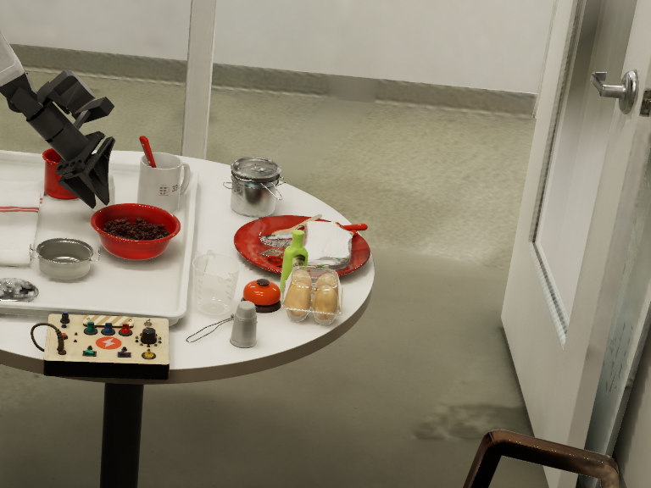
> Between the red plate at (252, 242) and the grey container at (247, 312), which is at greater depth?
red plate
> Next, the distance between the red bowl at (168, 219) and the chair at (487, 462). Measure in metres. No need to be exact. Just the number.
0.7
> So how far away from us is the wooden busy board at (91, 335) in this picture? Measure in metres. No need to be exact. Just the number.
2.3
> Need depth of the eggs at (323, 302) from the camera. Measure in metres. No need to be exact. Just the number.
2.4
> In this image, is point (185, 196) over 1 meter away from the camera? True or false?
True
> I'd like the distance from the camera to point (91, 469). Measure in metres. No need to be exact. Just the number.
3.3
